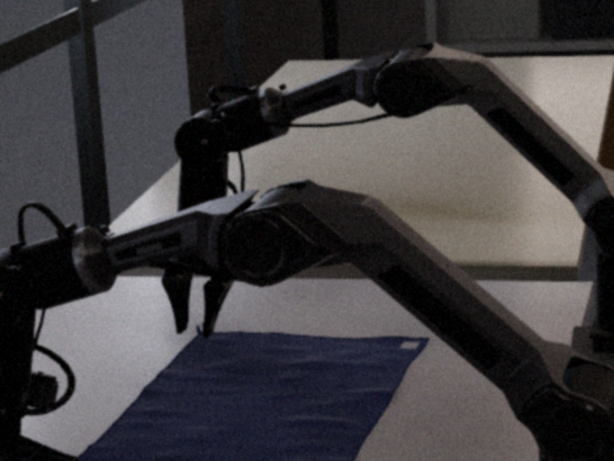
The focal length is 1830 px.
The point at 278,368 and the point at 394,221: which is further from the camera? the point at 278,368
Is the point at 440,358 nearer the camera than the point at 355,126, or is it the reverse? the point at 440,358
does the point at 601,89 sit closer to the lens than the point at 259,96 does no
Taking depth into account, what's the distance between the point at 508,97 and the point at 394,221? 0.57 m
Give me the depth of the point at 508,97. 1.98 m
